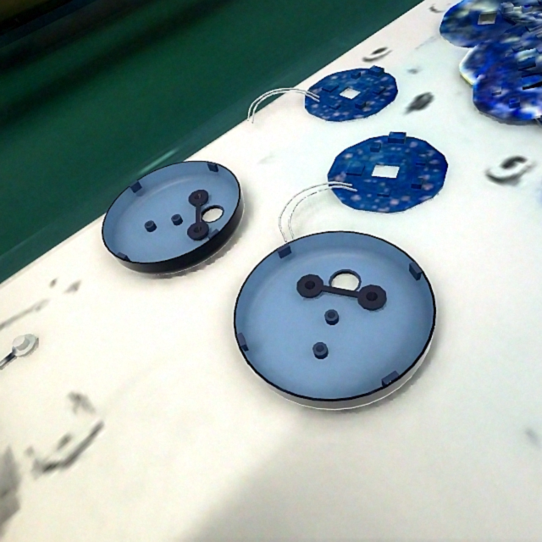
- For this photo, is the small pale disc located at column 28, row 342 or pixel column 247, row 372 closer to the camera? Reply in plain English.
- Between the small pale disc located at column 28, row 342 and pixel column 247, row 372, the one closer to the camera is pixel column 247, row 372.
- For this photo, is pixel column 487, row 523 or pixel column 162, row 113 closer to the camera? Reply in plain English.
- Between pixel column 487, row 523 and pixel column 162, row 113, the one closer to the camera is pixel column 487, row 523.
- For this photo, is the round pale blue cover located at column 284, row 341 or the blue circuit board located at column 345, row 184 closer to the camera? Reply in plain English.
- Between the round pale blue cover located at column 284, row 341 and the blue circuit board located at column 345, row 184, the one closer to the camera is the round pale blue cover.
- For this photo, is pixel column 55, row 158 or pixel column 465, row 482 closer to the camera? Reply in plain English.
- Between pixel column 55, row 158 and pixel column 465, row 482, the one closer to the camera is pixel column 465, row 482.
